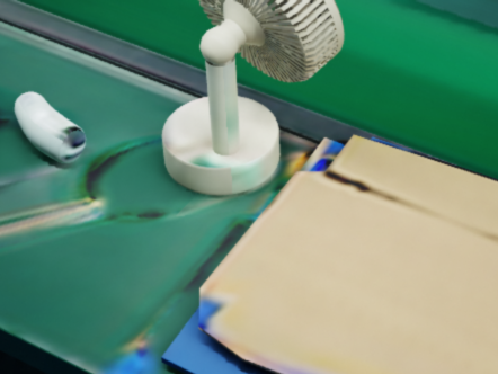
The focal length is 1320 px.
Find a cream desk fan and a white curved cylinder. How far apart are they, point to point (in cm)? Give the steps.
Cream desk fan: at (222, 160), depth ≈ 119.3 cm
White curved cylinder: at (61, 133), depth ≈ 123.1 cm
Offset across the image ≈ 15.4 cm
Depth offset = 123.1 - 119.3 = 3.8 cm
Distance = √(offset across the image² + depth offset²) = √(15.4² + 3.8²) = 15.9 cm
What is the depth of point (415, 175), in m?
1.177
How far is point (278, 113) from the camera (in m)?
1.292
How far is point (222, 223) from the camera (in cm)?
118.5
